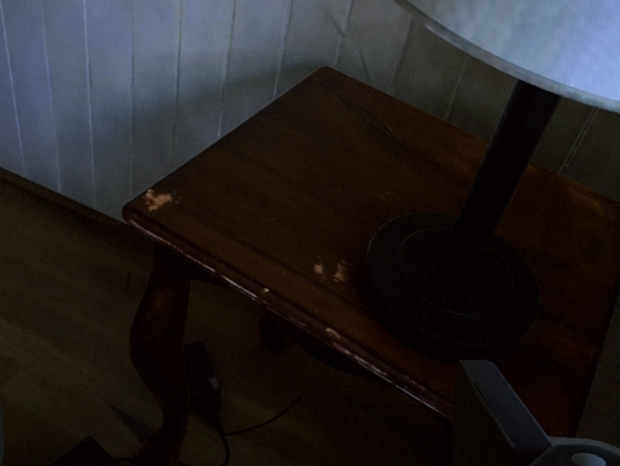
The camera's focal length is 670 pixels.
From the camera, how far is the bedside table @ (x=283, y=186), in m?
Around 0.656 metres.
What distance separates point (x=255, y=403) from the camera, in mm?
Around 1060 millimetres.
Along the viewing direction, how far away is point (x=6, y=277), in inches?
Around 45.5 inches.
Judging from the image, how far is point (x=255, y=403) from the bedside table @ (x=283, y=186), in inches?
Around 20.2 inches.
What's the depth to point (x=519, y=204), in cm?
Around 70.2 centimetres.
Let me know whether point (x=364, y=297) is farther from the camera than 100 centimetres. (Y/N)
N.
